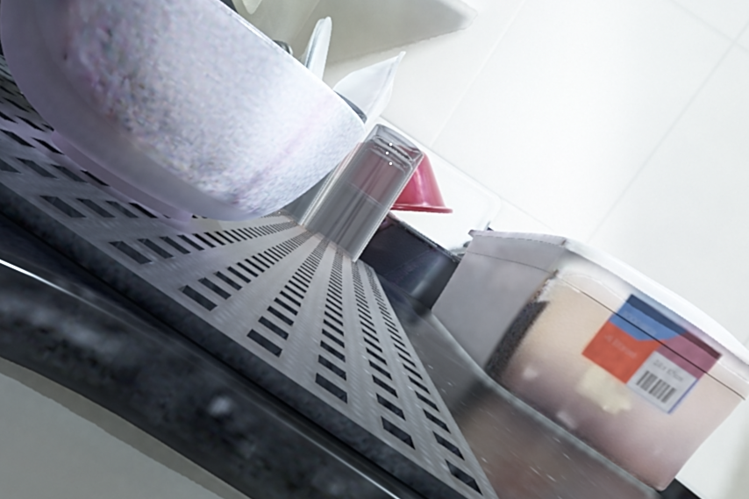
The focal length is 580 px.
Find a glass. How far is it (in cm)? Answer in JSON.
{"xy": [357, 188], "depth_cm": 55.2}
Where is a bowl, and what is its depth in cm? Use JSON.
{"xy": [167, 79], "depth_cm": 14.5}
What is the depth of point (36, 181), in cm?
13.4
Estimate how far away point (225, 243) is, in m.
0.224
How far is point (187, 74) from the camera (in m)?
0.144
